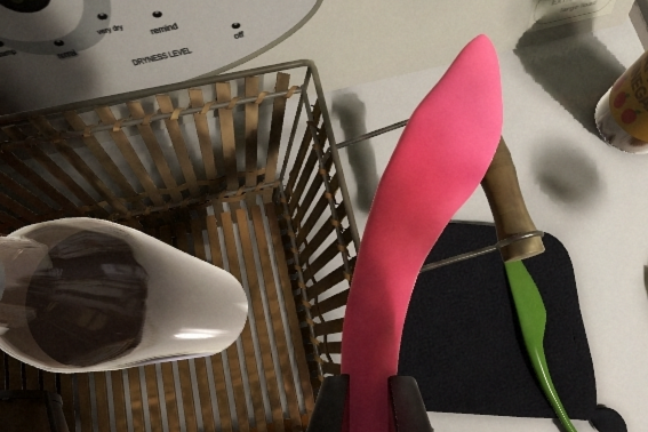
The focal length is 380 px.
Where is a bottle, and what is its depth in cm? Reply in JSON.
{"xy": [77, 269], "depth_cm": 13.1}
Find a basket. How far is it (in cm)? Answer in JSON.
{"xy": [293, 423], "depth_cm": 26.4}
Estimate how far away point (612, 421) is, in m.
0.261
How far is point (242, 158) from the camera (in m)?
0.307
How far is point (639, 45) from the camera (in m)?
0.324
